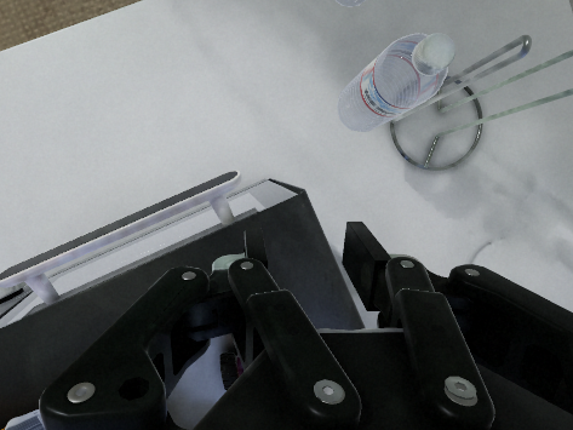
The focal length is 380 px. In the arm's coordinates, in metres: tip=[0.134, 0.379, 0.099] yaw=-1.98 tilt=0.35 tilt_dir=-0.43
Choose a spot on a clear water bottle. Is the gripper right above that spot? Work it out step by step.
Clear water bottle: at (383, 92)
Spot straight below the gripper: (270, 224)
Gap right in the picture ≈ 0.114 m
Gap up in the picture ≈ 0.120 m
Picture right, in the arm's axes = (cos(yaw), sin(yaw)) = (cos(-1.98), sin(-1.98)) = (-0.398, -0.917)
Picture up, in the arm's axes = (-sin(yaw), cos(yaw)) = (0.917, -0.398)
Move = gap right × picture right + gap up × picture up = 0.114 × (-0.398, -0.917) + 0.120 × (0.917, -0.398) = (0.065, -0.152) m
Target = tip + move = (0.134, 0.379) + (0.065, -0.152) = (0.199, 0.227) m
Distance to move = √(0.065² + (-0.152)²) = 0.165 m
Lined up (within 0.02 m)? 0.165 ≥ 0.02, so no
